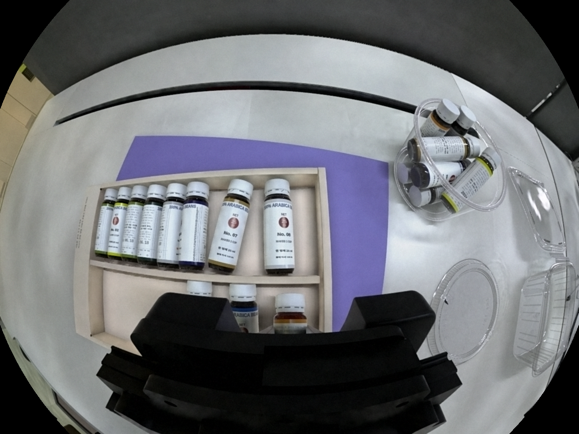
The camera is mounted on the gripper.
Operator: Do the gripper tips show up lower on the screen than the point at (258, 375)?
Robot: No.
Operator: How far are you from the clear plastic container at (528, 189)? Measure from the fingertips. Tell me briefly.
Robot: Looks like 412mm.
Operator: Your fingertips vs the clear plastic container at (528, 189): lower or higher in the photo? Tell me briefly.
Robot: In the photo, the fingertips appear lower than the clear plastic container at (528, 189).
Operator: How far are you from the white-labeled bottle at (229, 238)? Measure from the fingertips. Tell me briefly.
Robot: Looks like 85mm.
